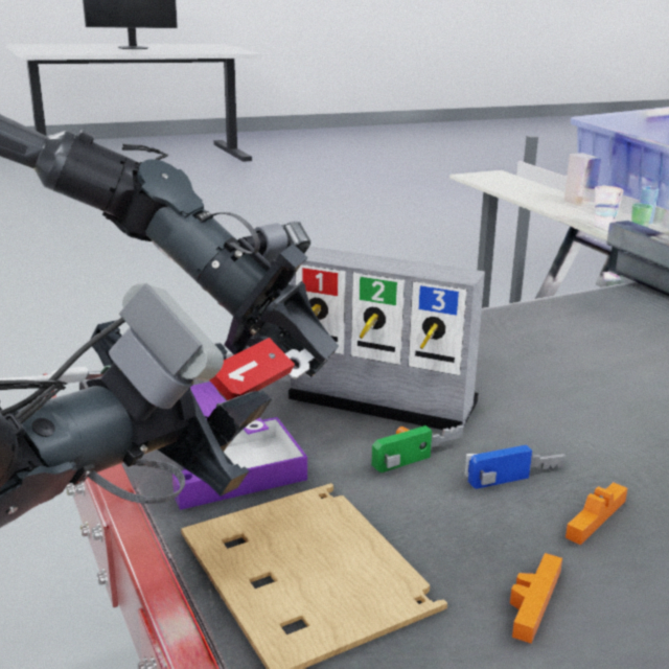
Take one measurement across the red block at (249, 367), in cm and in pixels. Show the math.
True span ≈ 3.6 cm
Edge pixels: (241, 352), (260, 388)
Span in pixels = √((260 - 241)² + (388 - 352)²) = 41 px
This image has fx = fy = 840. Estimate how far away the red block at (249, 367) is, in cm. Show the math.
Distance from the camera = focal length · true span / span in pixels = 840 · 3.6 / 41 = 73.8 cm
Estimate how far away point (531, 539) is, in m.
0.789
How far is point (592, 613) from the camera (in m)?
0.701
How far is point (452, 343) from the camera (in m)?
0.934
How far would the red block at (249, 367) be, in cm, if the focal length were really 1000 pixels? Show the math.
Distance from the camera = focal length · true span / span in pixels = 1000 · 3.6 / 41 = 87.8 cm
